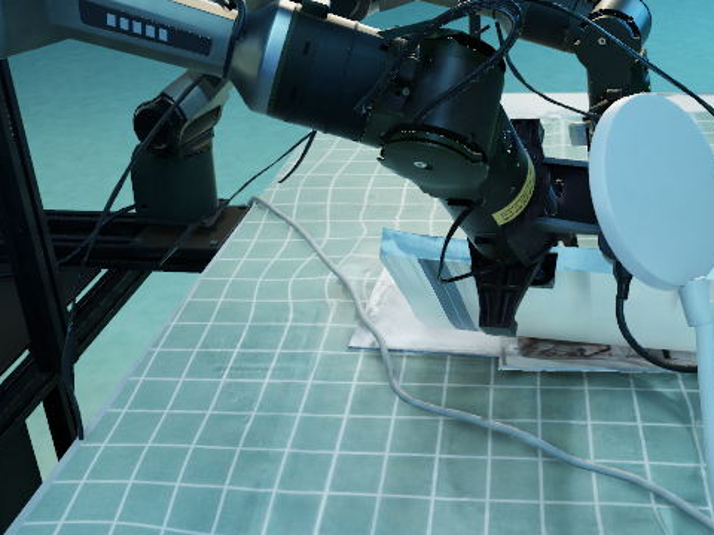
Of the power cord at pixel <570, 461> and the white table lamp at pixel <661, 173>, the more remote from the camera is the power cord.
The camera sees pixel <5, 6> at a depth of 44.2 centimetres.
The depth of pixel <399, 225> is 111.7 centimetres.
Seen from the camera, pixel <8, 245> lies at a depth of 90.7 centimetres.
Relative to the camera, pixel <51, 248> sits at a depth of 93.0 centimetres.
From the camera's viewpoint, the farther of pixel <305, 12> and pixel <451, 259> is pixel <451, 259>.
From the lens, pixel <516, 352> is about 84.7 centimetres away.
